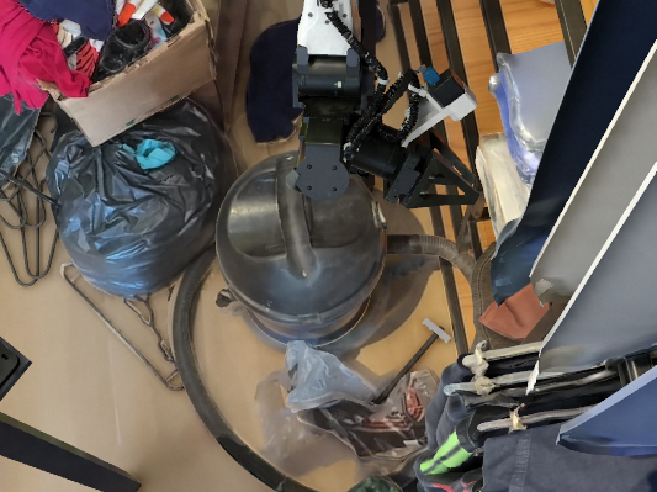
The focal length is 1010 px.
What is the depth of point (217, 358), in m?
2.139
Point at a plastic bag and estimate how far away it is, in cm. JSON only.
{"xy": [398, 430], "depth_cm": 203.7}
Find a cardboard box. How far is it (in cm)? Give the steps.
Location: (97, 117)
Endpoints: (75, 125), (213, 32)
Apparent size = √((213 - 75)² + (125 - 32)²) = 166 px
True size ≈ 30.6 cm
Depth = focal length · true size / apparent size = 1010 · 30.6 / 166 = 186.2 cm
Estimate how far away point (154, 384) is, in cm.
213.4
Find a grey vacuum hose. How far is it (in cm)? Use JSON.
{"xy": [227, 440], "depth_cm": 202.7}
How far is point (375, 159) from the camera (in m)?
1.112
